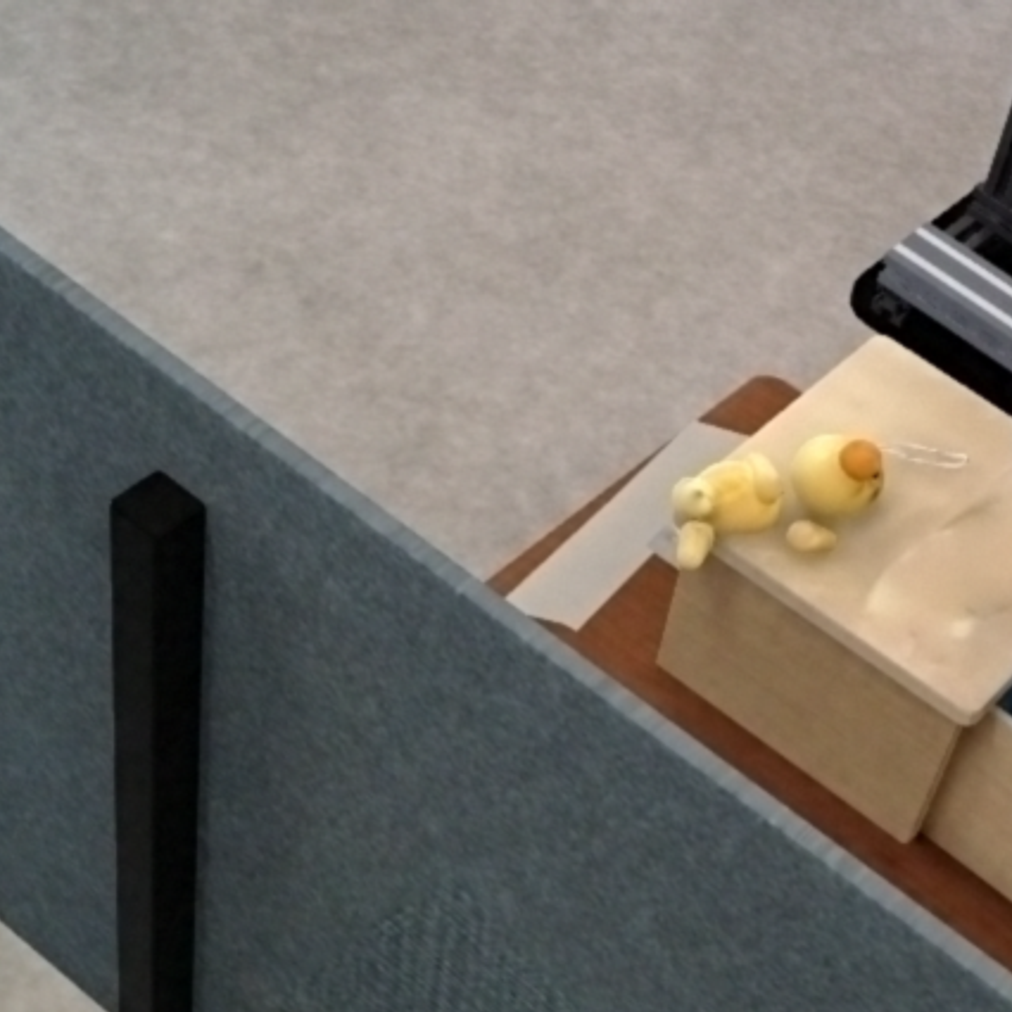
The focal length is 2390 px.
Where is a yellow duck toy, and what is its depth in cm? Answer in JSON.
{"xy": [751, 485], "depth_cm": 92.2}
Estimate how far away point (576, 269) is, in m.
2.15
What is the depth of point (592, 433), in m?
2.03
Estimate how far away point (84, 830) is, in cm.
89.8
